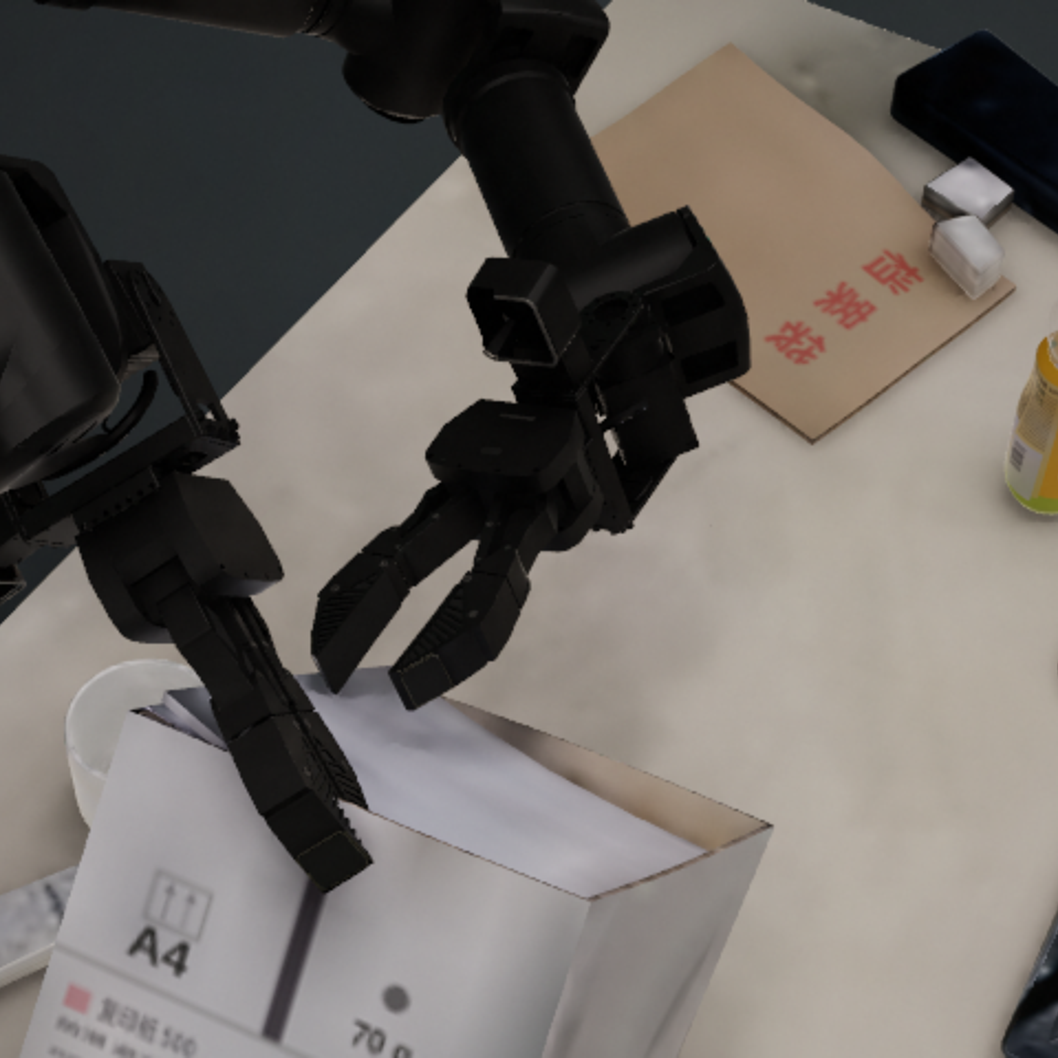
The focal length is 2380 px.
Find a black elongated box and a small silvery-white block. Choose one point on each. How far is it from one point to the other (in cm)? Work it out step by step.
Black elongated box: pixel (997, 120), depth ≈ 185.1 cm
Small silvery-white block: pixel (979, 186), depth ≈ 183.0 cm
Offset in the image plane ≈ 5.8 cm
Depth offset = 185.1 - 183.0 = 2.1 cm
Total distance = sqrt(offset in the image plane^2 + depth offset^2) = sqrt(5.8^2 + 2.1^2) = 6.2 cm
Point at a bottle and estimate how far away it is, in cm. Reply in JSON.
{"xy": [1054, 450], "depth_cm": 157.6}
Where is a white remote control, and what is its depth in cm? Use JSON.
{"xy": [18, 922], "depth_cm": 140.7}
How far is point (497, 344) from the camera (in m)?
1.242
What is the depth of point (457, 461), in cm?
124.3
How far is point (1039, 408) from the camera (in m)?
1.565
